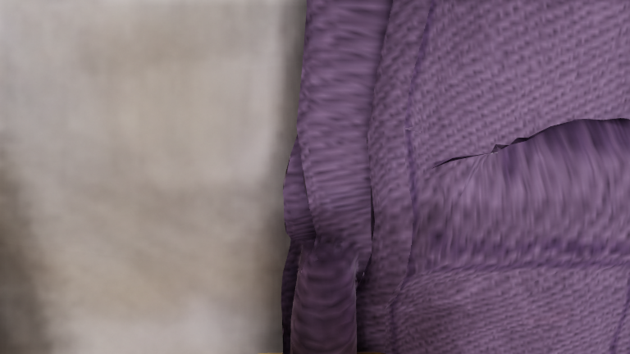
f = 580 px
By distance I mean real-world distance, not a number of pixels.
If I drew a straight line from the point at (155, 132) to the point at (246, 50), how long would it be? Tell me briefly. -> Close to 2.0 centimeters.
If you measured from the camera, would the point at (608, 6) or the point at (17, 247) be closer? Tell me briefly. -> The point at (608, 6) is closer to the camera.
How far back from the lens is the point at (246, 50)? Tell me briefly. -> Roughly 8.1 centimeters.
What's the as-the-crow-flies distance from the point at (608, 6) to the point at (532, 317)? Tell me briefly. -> roughly 4.5 centimeters
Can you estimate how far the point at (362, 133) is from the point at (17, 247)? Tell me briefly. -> That's roughly 6.5 centimeters.
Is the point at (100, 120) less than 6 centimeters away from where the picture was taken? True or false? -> false
